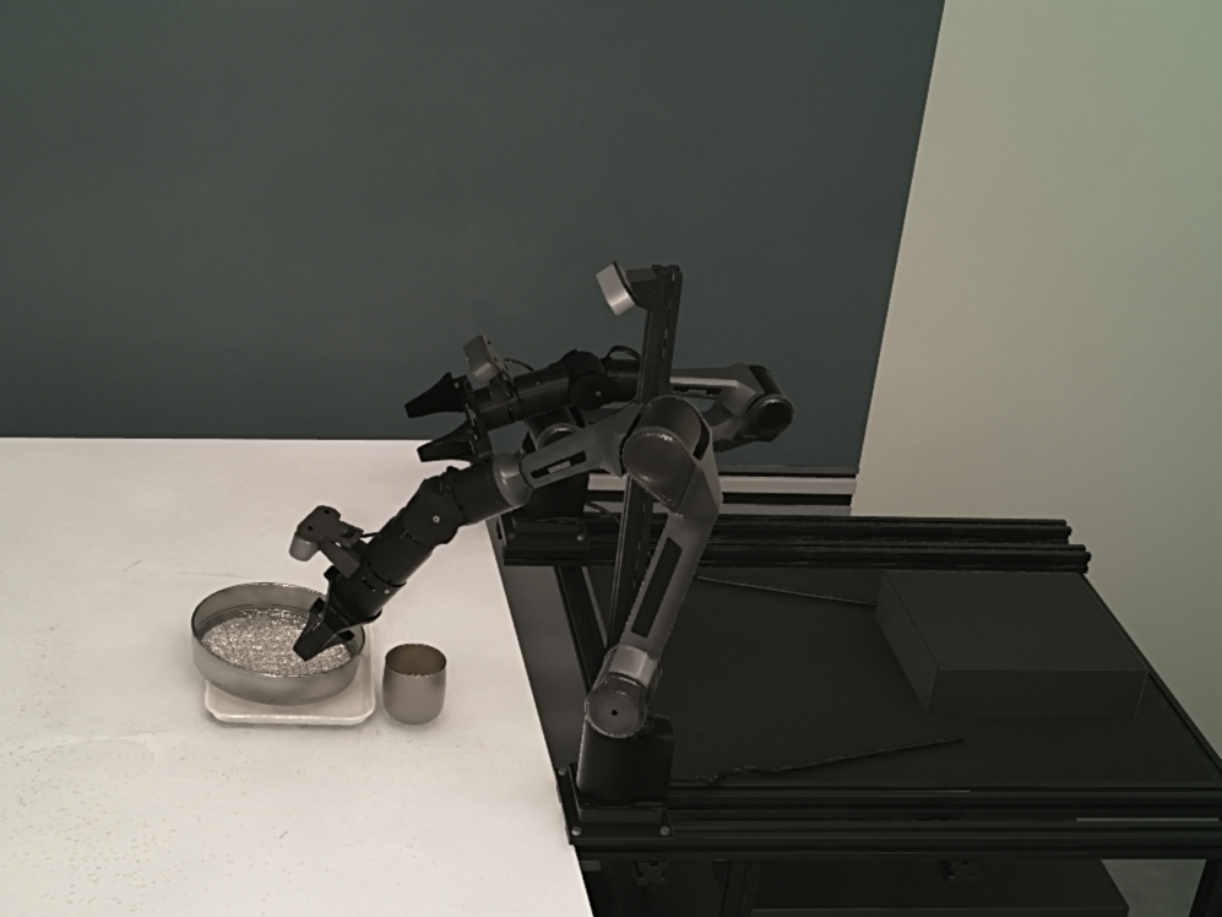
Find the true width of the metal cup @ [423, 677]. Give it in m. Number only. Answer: 0.07
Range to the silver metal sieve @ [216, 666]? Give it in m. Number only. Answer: 2.17
